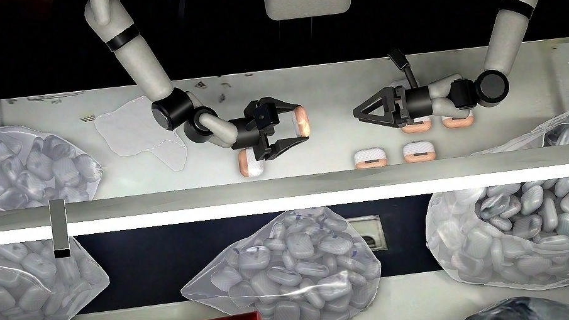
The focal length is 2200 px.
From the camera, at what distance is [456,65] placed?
14.376 feet

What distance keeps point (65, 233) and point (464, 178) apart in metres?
0.614

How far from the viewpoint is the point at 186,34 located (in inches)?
198.18

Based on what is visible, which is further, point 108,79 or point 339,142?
point 108,79

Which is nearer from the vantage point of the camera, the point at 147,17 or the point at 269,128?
the point at 269,128

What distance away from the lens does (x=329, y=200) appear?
3355mm

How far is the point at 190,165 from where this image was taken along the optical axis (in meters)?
4.246

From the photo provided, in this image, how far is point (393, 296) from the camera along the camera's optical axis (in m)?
4.092

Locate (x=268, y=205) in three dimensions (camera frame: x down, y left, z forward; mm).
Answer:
(69, 25, 3342)

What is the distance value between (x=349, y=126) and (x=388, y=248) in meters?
0.285

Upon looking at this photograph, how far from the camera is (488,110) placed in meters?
4.324

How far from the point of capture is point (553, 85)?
4358 millimetres

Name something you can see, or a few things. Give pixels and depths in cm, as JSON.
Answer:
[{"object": "flat clear bag", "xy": [138, 127], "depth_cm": 428.7}]

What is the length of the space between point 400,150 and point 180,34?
96.5 centimetres

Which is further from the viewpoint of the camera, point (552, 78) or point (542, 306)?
point (552, 78)

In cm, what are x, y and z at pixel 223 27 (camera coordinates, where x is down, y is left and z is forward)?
(-32.2, 14.9, 535.8)

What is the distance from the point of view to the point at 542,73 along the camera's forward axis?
172.17 inches

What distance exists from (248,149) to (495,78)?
1.639 feet
